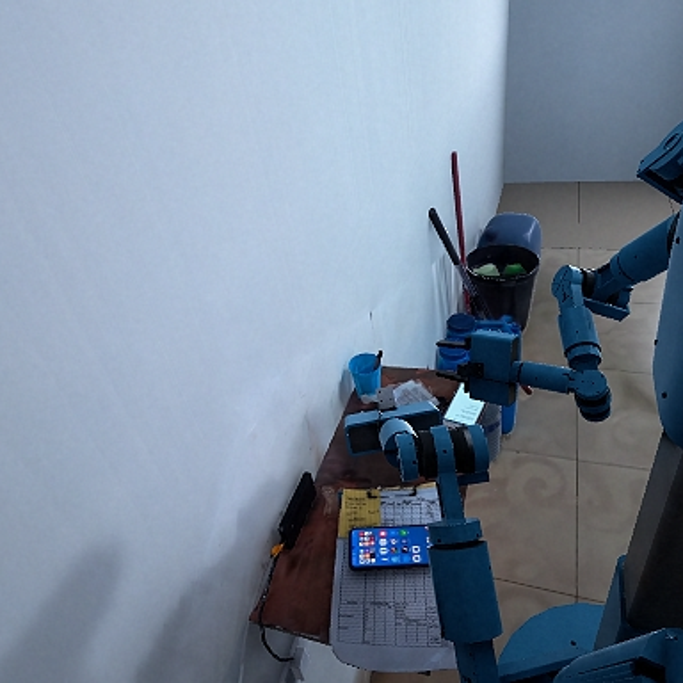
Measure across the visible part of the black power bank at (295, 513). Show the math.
True size ≈ 13.1 cm
Opposite edges: (285, 538), (312, 476)
Size in the image = √((312 − 285)² + (538 − 476)²) = 68 px
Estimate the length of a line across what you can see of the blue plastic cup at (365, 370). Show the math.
True size ≈ 9.6 cm
Opposite edges: (361, 354), (371, 394)
Size in the image = √((371 − 361)² + (394 − 354)²) = 41 px
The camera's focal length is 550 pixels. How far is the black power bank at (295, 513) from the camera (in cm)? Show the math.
Depth = focal length × true size / size in the image = 550 × 13.1 / 68 = 106.0 cm
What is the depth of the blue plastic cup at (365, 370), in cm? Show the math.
Depth = focal length × true size / size in the image = 550 × 9.6 / 41 = 128.8 cm
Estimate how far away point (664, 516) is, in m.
0.74
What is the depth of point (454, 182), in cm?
223.6
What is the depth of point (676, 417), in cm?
60.1
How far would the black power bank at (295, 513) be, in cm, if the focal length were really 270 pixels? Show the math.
Depth = focal length × true size / size in the image = 270 × 13.1 / 68 = 52.0 cm
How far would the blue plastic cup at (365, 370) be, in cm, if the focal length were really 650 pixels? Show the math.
Depth = focal length × true size / size in the image = 650 × 9.6 / 41 = 152.2 cm
